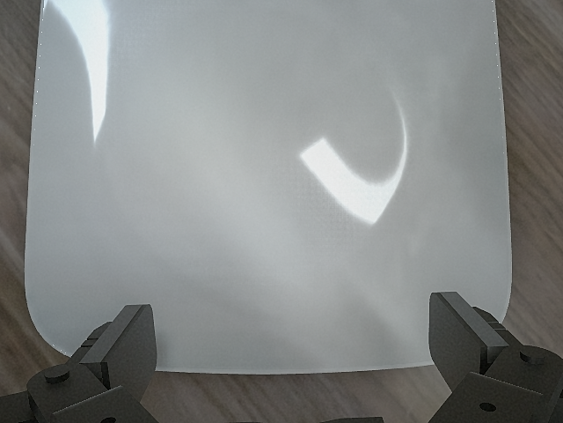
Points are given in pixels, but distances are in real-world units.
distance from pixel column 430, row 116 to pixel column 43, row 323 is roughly 19.1 cm
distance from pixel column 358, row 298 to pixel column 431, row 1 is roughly 14.1 cm
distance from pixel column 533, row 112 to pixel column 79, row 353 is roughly 22.3 cm
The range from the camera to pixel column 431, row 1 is 22.0 cm.
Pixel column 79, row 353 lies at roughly 12.1 cm from the camera.
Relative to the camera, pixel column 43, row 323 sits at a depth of 19.0 cm.
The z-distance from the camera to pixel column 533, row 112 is 23.0 cm.
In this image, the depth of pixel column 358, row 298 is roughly 20.7 cm.
